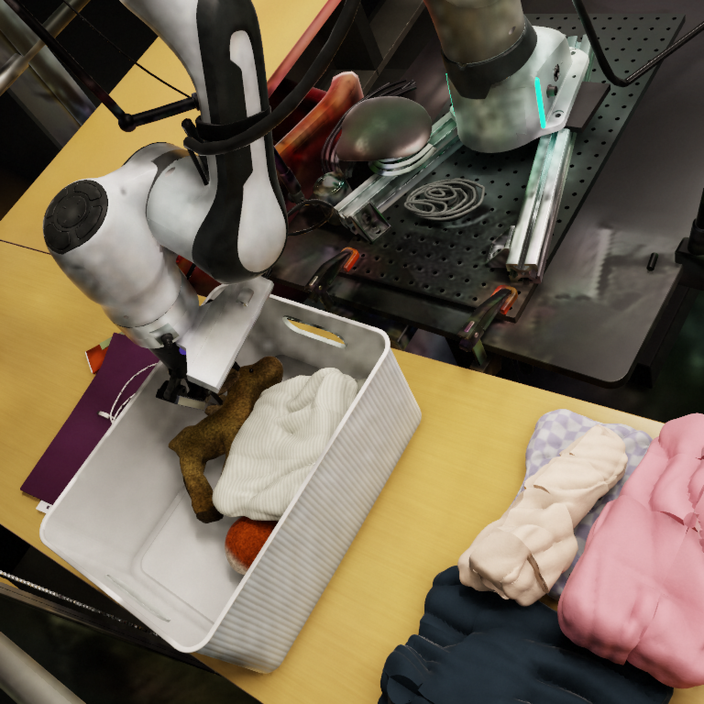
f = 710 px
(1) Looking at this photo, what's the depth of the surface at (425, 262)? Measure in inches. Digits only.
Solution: 39.5
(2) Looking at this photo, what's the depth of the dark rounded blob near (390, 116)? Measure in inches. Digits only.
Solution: 42.3
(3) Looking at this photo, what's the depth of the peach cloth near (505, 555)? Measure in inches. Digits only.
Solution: 26.0
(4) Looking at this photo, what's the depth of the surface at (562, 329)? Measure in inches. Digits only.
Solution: 34.4
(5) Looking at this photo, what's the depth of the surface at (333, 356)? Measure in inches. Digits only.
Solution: 36.6
